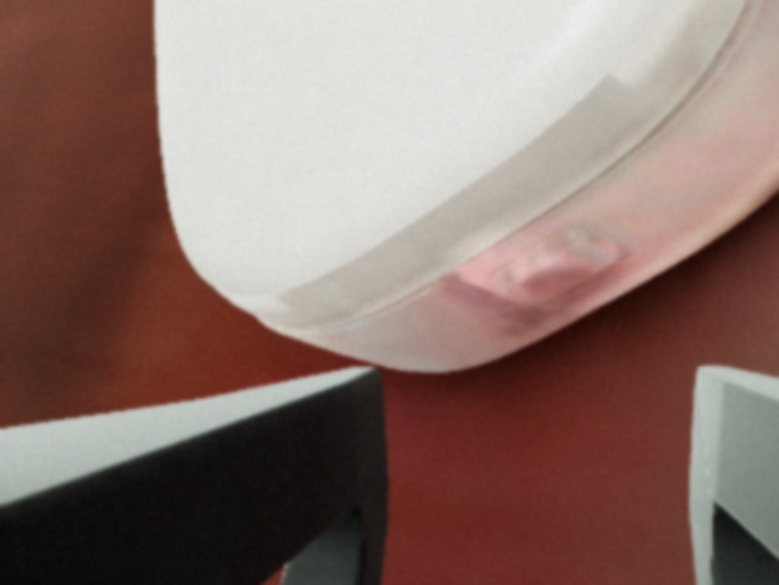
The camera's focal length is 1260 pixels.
Along the gripper's pointing direction, pixel (681, 429) lies ahead of the fingertips by 64 mm.
The arm's lateral step to align the jaws with pixel (681, 429) is 20 mm right.
